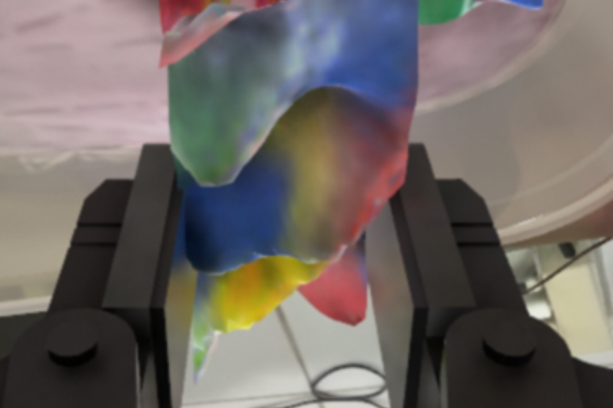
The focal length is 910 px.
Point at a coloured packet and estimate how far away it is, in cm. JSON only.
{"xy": [307, 185], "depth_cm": 11.1}
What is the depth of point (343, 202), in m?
0.109
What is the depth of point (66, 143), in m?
0.226
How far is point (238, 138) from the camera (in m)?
0.097
